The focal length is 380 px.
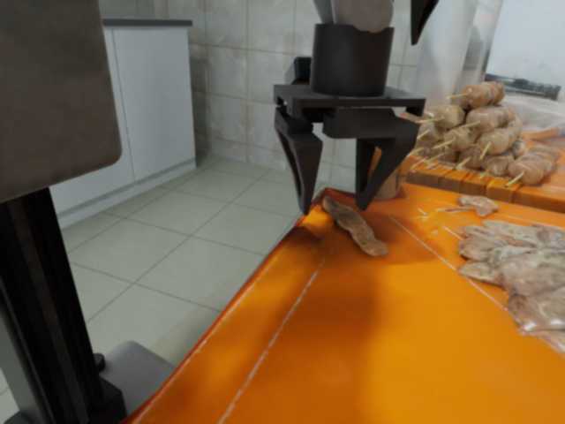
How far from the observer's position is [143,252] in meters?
1.607

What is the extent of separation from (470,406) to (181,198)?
1.981 metres

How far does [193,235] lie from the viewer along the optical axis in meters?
1.745

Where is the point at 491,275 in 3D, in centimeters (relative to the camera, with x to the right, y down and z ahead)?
(18.6, 5.6, 33.4)

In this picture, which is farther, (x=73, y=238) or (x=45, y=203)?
(x=73, y=238)

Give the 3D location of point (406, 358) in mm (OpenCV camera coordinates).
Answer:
(85, 100, 257)

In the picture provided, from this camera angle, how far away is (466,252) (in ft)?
1.200

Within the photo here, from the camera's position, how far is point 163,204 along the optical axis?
2004mm

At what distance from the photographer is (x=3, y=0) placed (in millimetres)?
298

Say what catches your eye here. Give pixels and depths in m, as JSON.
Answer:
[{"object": "meat skewer", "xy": [523, 166], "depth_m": 0.536}, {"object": "raw meat strip", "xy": [341, 212], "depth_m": 0.432}]

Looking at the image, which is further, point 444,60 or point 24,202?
point 444,60

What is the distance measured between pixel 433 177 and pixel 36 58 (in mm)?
505

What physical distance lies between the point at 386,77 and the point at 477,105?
0.374m

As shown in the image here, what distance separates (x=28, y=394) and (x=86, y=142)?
44.7 centimetres

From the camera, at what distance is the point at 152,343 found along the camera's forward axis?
46.25 inches

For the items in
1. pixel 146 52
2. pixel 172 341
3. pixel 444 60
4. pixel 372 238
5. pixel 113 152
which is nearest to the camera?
pixel 372 238

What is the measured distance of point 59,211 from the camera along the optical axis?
66.48 inches

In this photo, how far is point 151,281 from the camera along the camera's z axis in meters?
1.439
